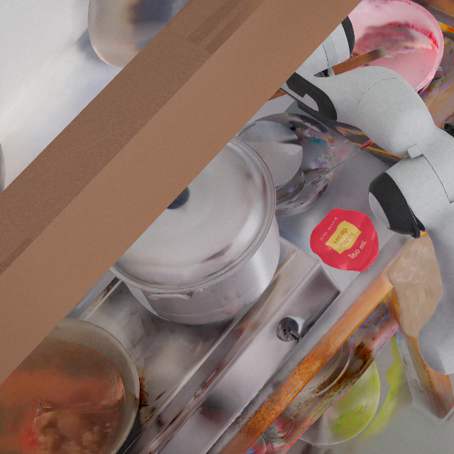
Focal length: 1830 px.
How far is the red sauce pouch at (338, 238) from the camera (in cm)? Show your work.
Actual size ≈ 14.3 cm
Opposite edges: (311, 234), (378, 245)
Apparent size = sqrt((378 - 311)^2 + (245 - 234)^2) = 68 px
Distance = focal length * actual size / apparent size = 1830 * 14.3 / 68 = 384.8 cm
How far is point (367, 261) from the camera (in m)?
3.67
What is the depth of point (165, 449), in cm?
344.7
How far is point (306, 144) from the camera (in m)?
3.86
